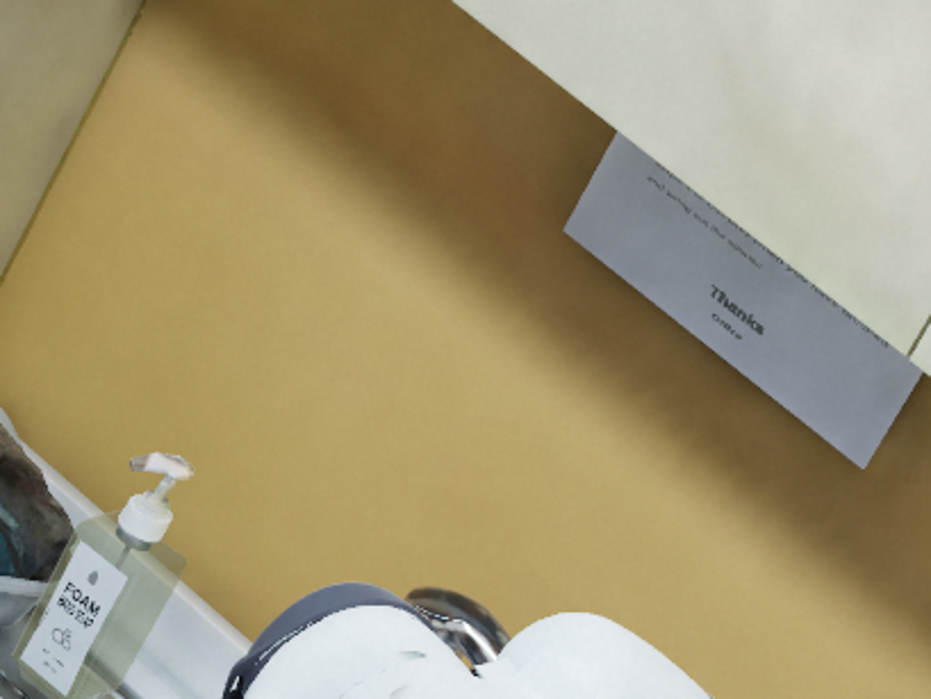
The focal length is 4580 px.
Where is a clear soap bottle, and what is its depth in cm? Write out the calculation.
Position in the image: (92, 602)
Endpoints: (48, 583), (145, 638)
Apparent span = √((145 − 48)² + (638 − 583)²) = 112 px
Physical span ≈ 8.7 cm
Distance from the camera = focal length × physical span / apparent span = 4580 × 8.7 / 112 = 355.8 cm
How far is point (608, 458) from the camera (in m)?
3.323
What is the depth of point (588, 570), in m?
3.334
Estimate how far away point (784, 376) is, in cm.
324.7
